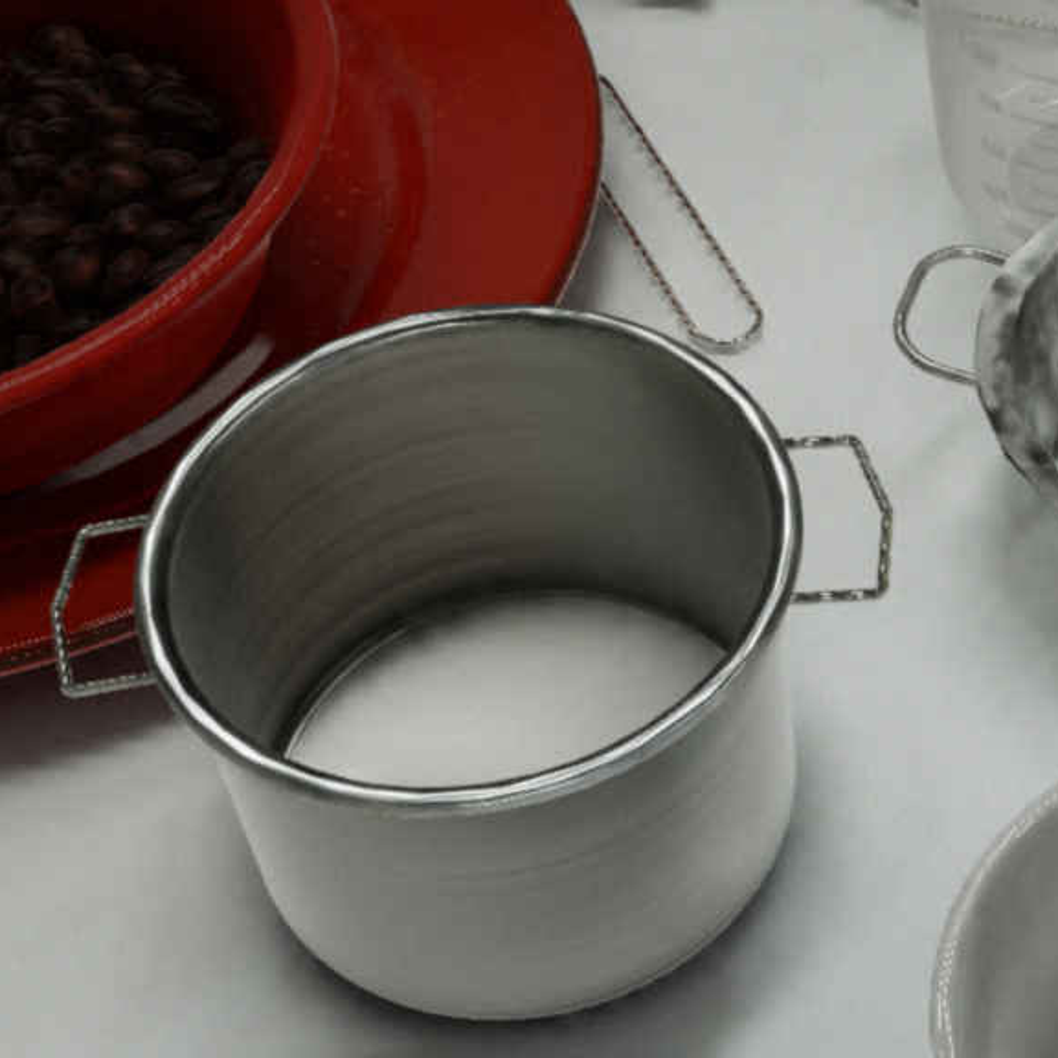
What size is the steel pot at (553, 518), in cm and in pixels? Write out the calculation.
True size: about 11.0 cm
Opposite edges: (275, 371), (762, 880)
Size in the image = sqrt((762 - 275)^2 + (880 - 371)^2) = 704 px
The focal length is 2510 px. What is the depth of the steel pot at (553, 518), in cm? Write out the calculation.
Depth = focal length * true size / size in the image = 2510 * 11.0 / 704 = 39.2 cm
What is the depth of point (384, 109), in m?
0.53
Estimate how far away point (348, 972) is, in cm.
39.0
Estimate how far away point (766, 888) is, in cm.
40.5
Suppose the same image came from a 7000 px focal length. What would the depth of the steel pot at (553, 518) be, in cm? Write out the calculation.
Depth = focal length * true size / size in the image = 7000 * 11.0 / 704 = 109.4 cm
